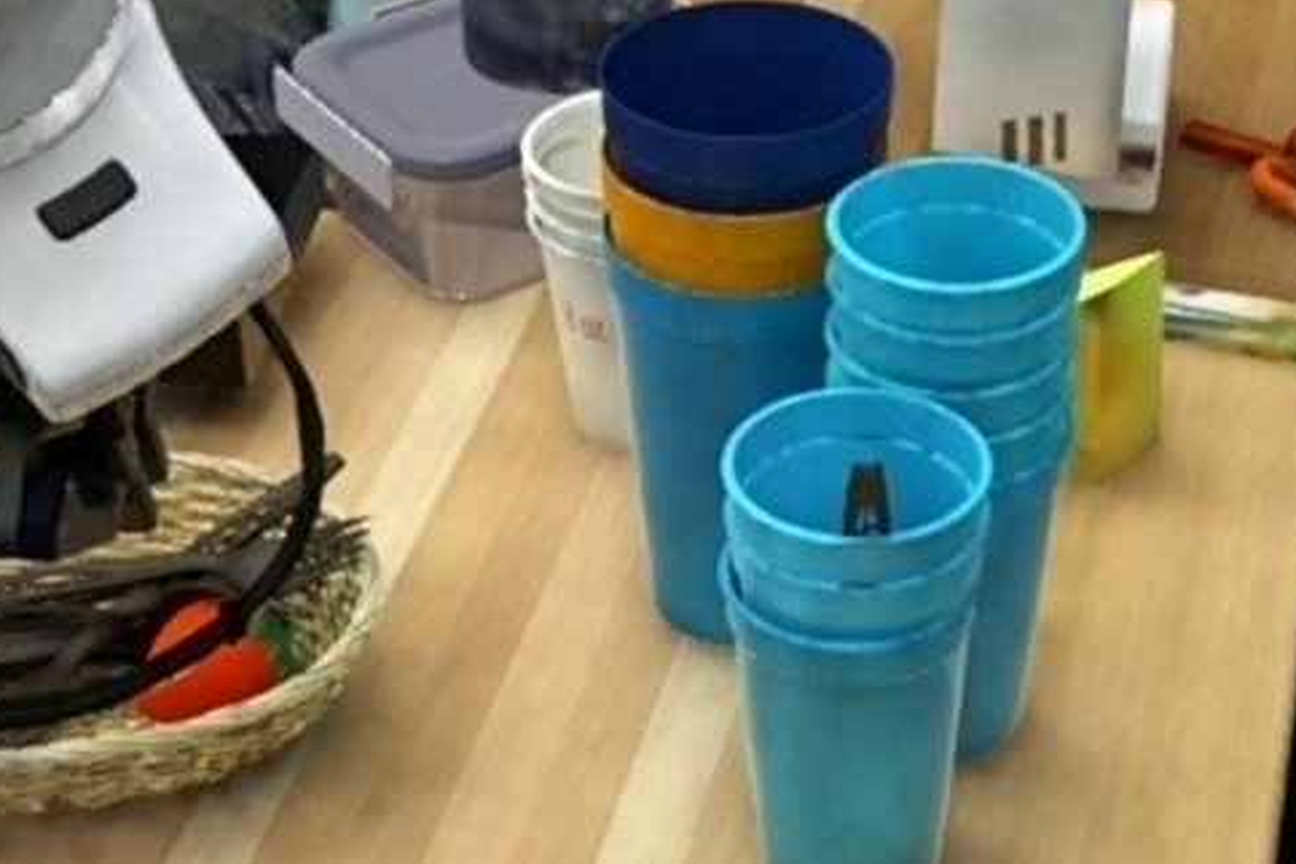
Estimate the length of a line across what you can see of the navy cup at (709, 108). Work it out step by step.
Actual size ≈ 8.8 cm
Opposite edges: (601, 108), (890, 108)
Size in the image = 890 - 601 = 289 px
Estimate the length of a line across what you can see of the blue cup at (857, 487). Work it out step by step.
Actual size ≈ 7.3 cm
Opposite edges: (727, 487), (990, 487)
Size in the image = 990 - 727 = 263 px
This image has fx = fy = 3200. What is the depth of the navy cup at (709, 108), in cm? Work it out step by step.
Depth = focal length × actual size / size in the image = 3200 × 8.8 / 289 = 97.4 cm
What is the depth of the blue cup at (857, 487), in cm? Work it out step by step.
Depth = focal length × actual size / size in the image = 3200 × 7.3 / 263 = 88.8 cm
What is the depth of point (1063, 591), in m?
1.100
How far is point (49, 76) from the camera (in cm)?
66.0
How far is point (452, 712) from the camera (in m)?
1.055
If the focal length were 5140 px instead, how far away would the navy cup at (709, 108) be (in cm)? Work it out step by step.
Depth = focal length × actual size / size in the image = 5140 × 8.8 / 289 = 156.5 cm
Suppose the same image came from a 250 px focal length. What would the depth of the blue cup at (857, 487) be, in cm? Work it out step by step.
Depth = focal length × actual size / size in the image = 250 × 7.3 / 263 = 6.9 cm
